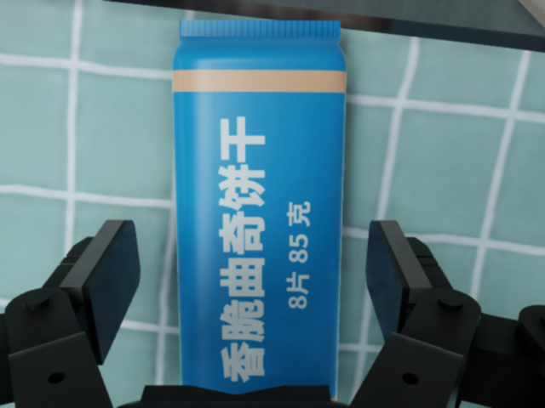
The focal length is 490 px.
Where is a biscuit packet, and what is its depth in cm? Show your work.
Location: (235, 121)
Opposite edges: (175, 209), (342, 210)
Apparent span = √((342 − 175)² + (210 − 209)²) = 167 px
Real span ≈ 5.1 cm
Depth = focal length × real span ÷ apparent span = 490 × 5.1 ÷ 167 = 15.0 cm
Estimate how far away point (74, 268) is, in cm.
11.5
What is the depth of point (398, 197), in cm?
18.2
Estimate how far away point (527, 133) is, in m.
0.18
